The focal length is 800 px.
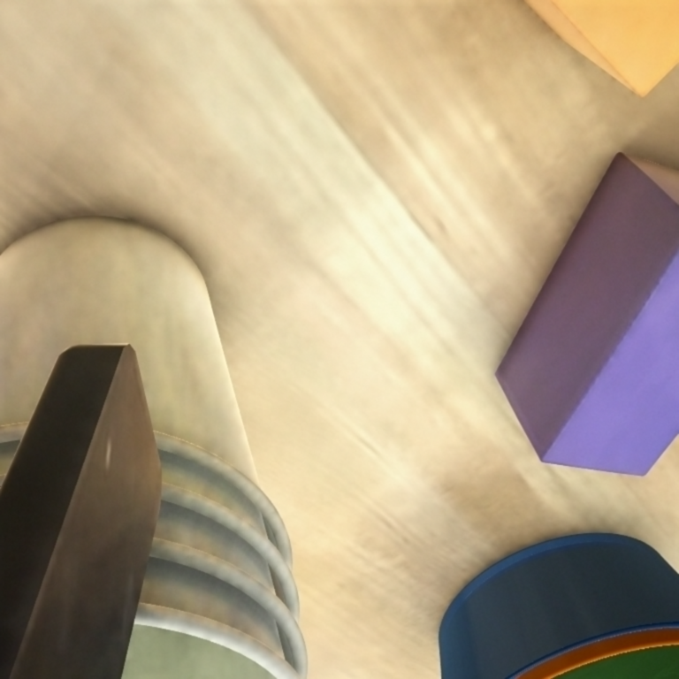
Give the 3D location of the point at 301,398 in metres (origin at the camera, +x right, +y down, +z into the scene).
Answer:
(-0.012, 0.018, 0.240)

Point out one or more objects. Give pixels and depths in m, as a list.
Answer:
- orange bowl (628, 641): 0.253 m
- blue bowl (643, 589): 0.274 m

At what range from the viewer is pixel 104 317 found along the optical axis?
15.2cm

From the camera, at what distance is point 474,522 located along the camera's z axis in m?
0.290

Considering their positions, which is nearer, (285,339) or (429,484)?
(285,339)

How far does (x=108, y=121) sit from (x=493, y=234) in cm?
10.3

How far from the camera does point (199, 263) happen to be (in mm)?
207

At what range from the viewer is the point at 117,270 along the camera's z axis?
170 millimetres

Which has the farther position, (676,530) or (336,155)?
(676,530)

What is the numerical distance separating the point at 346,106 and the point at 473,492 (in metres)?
0.149

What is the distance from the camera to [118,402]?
0.237 feet

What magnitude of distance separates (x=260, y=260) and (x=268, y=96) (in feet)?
0.143

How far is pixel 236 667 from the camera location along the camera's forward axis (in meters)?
0.150

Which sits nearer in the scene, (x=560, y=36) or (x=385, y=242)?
(x=560, y=36)

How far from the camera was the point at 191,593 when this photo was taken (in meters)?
0.108

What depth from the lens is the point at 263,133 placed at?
0.622 feet

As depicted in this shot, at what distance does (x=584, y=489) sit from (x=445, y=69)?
0.168 m

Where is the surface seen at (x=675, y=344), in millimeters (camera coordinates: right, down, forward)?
(84, 1, 200)
